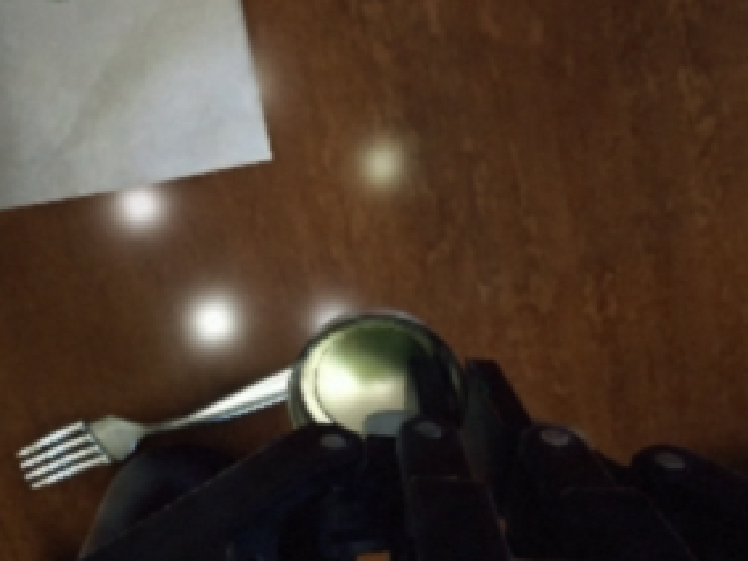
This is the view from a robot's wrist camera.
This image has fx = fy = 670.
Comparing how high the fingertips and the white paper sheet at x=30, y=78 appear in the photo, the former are lower.
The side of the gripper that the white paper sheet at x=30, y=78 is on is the left.
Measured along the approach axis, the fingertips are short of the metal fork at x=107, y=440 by 121 millimetres.
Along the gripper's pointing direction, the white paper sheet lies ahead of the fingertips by 119 millimetres.
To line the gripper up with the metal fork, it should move 134 millimetres to the left and 85 millimetres down.
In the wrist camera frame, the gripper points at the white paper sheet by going up.
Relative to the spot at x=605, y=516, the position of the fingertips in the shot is higher.
